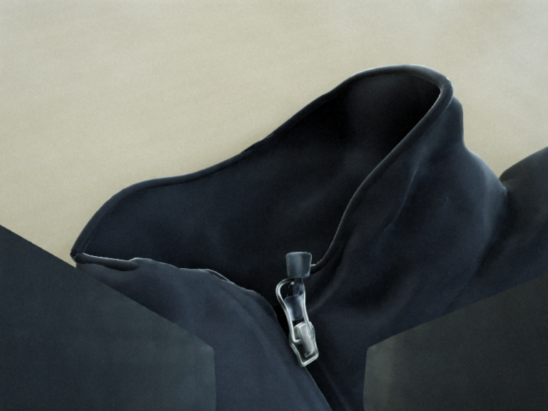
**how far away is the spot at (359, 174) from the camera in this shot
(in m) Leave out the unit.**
0.227

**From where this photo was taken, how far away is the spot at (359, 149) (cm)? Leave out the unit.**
23.1

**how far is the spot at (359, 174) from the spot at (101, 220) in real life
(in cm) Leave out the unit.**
12.5

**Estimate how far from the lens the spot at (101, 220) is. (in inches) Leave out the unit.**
6.3

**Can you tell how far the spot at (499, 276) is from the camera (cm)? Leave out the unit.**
15.4

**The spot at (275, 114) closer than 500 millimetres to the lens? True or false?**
True

